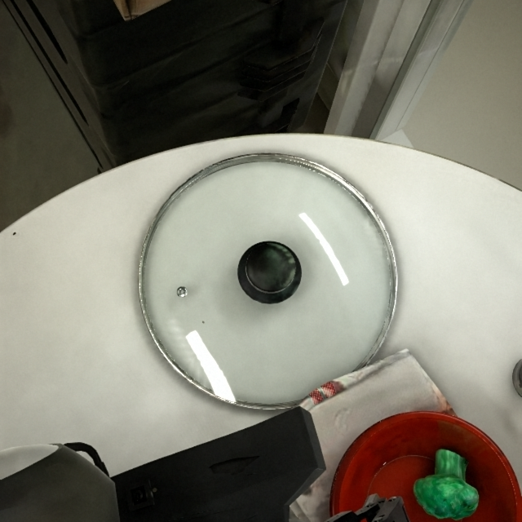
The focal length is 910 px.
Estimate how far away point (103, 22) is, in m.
0.864
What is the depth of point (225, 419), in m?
0.846
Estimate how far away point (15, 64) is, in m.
1.688
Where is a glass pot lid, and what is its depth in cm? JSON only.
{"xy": [240, 307], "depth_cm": 83.9}
